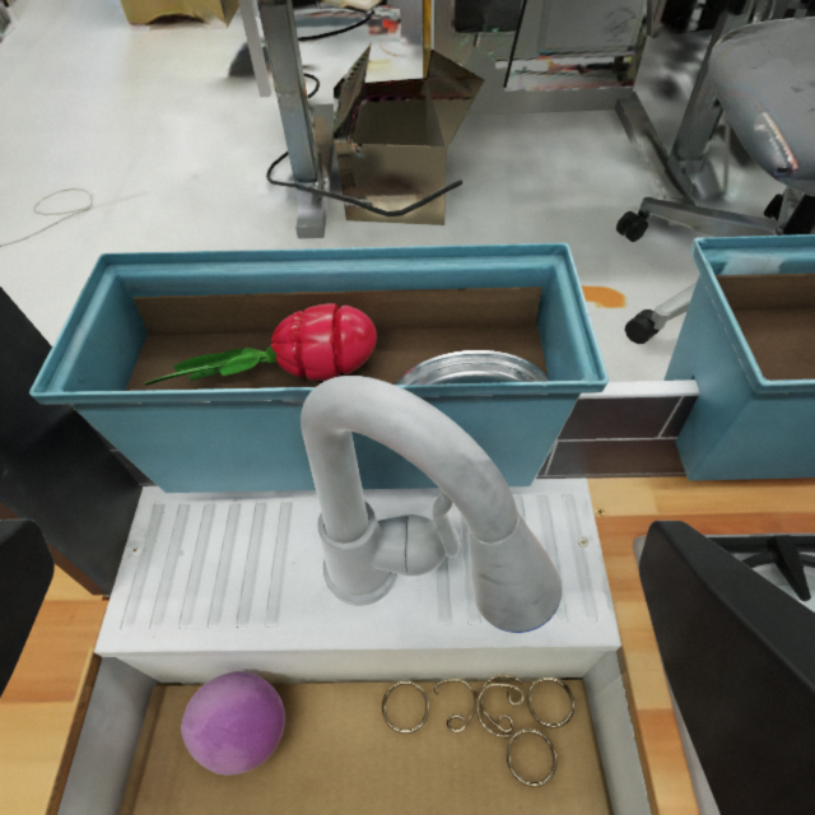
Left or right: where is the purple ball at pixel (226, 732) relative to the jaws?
Left.

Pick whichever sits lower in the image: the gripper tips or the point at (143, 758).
The point at (143, 758).

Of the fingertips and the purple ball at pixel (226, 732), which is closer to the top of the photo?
The fingertips.

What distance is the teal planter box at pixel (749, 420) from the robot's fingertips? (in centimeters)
28.0 cm.

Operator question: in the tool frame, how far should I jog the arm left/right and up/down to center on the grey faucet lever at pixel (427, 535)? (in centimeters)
2.0 cm to the right / 17.1 cm down.

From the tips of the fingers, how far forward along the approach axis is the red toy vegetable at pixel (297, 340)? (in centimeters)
21.5 cm.

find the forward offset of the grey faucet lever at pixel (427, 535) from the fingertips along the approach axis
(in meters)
0.189 m.

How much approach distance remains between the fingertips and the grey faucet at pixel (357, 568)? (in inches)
7.1 in.

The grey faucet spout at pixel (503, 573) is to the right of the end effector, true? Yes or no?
Yes.

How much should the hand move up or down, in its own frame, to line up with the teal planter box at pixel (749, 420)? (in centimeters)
9.3 cm down.

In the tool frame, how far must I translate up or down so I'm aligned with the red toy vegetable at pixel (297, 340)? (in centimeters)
6.0 cm down.

